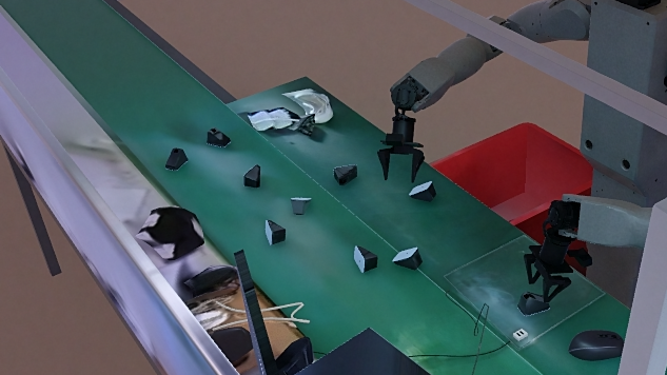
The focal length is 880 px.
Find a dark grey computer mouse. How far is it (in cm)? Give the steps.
Location: (601, 346)
Edge pixels: (596, 329), (596, 360)
Apparent size = 360 − 329 = 31 px
Real size ≈ 6.9 cm
Depth = focal length × real size / apparent size = 880 × 6.9 / 31 = 195.9 cm
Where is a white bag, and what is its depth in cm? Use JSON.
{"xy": [322, 104], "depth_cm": 285.5}
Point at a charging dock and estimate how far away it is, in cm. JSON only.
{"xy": [532, 301], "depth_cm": 206.9}
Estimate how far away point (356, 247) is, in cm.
226.5
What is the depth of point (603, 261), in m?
2.43
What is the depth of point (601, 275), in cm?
246.2
